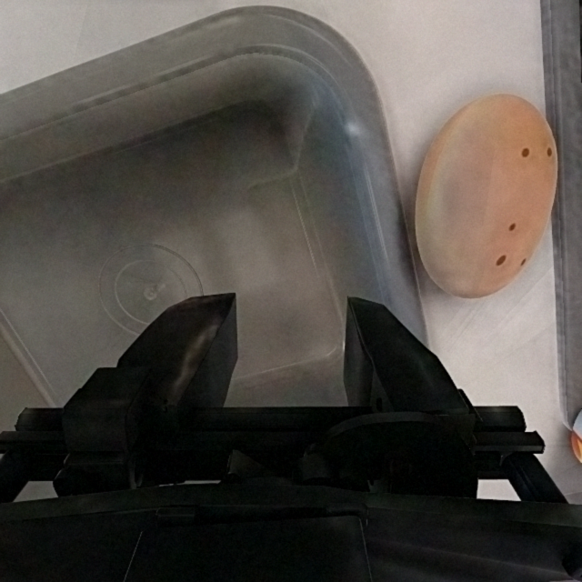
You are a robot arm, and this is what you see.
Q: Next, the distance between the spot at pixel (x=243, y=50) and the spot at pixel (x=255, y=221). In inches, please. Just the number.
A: 3.8
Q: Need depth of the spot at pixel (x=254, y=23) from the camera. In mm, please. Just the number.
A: 115
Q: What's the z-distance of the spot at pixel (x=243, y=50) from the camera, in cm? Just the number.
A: 11.8
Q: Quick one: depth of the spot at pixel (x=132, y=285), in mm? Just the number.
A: 222
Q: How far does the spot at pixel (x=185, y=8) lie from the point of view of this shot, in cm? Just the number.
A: 11.8
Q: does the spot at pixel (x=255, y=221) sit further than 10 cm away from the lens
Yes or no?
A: yes
